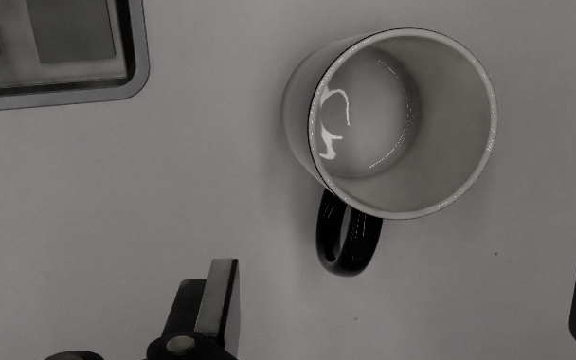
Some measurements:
What's the camera depth reading for the surface at (116, 180)? Round it. Reply in plain English.
The surface at (116, 180) has a depth from the camera of 34 centimeters.
Which object lies further away from the lens, the mug at (413, 126) or the surface at (430, 197)? Reply in plain English.
Between the surface at (430, 197) and the mug at (413, 126), the one that lies farther from the camera is the mug at (413, 126).
Check whether the distance from the camera to the surface at (274, 86) is below 20 centimeters. Answer yes or no.
no
Between the mug at (413, 126) and the surface at (47, 42), what's the distance? Round it. Reply in plain English.
The mug at (413, 126) and the surface at (47, 42) sit about 23 centimeters from each other.
Roughly how far is the surface at (251, 322) from the surface at (24, 45) in the actual scene? Round it. Reply in plain English.
From the surface at (251, 322) to the surface at (24, 45) it is 22 centimeters.
How far apart are the surface at (430, 197) and the surface at (124, 189) in real space, point to point? Round it. Reply in plain English.
In the real scene, the surface at (430, 197) and the surface at (124, 189) are separated by 17 centimeters, point to point.
